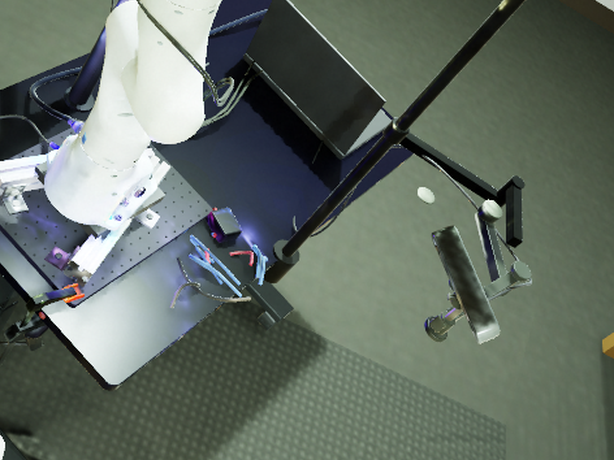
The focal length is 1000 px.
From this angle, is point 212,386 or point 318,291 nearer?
point 212,386

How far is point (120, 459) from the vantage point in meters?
2.43

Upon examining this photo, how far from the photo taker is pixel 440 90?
1683mm

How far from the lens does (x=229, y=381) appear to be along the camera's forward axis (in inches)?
107.57

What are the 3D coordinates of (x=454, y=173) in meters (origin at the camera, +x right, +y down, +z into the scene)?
(0.266, -0.102, 1.807)

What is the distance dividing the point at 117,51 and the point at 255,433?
141.9 centimetres

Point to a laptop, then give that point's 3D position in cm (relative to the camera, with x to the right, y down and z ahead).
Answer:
(321,107), at (3.4, -27.9, 226.0)

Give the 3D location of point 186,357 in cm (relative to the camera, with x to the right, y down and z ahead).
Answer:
(-32.8, 34.9, 270.4)

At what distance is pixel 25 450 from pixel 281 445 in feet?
2.32

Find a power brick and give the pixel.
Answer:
[223,217]

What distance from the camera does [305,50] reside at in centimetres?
219.1

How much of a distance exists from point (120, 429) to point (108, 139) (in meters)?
1.10

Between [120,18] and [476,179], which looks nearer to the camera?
[120,18]

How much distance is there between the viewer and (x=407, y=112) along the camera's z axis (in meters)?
1.73

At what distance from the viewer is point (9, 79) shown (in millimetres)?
2951

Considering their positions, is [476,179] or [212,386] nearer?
[476,179]

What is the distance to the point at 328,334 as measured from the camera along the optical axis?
3016 mm

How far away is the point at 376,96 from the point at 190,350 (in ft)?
3.21

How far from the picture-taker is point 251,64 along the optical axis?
91.14 inches
